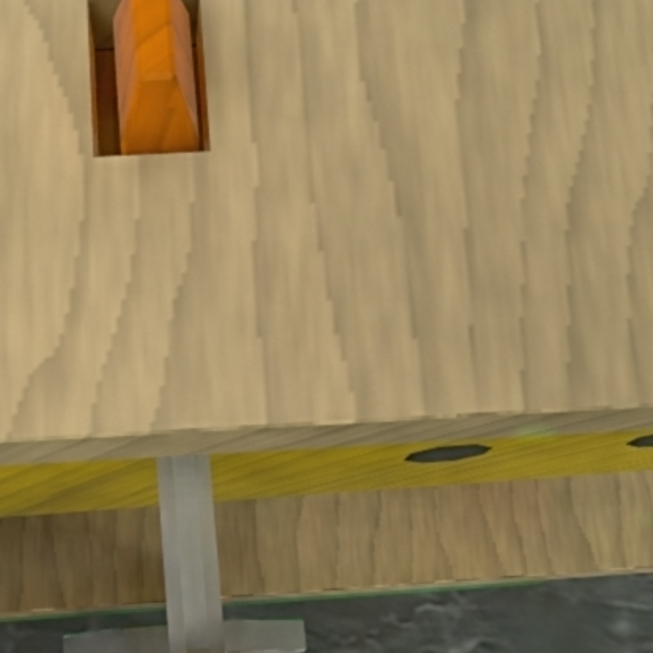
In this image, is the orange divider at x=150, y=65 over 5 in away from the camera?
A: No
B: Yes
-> A
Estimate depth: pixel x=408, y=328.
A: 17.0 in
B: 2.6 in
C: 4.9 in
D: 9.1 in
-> B
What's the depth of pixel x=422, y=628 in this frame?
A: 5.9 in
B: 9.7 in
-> B
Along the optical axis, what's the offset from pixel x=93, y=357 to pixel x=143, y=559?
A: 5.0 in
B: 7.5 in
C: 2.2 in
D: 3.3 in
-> D
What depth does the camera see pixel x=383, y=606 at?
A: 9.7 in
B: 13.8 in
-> A
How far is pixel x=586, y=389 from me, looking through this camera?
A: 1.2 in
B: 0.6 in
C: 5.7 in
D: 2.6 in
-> D
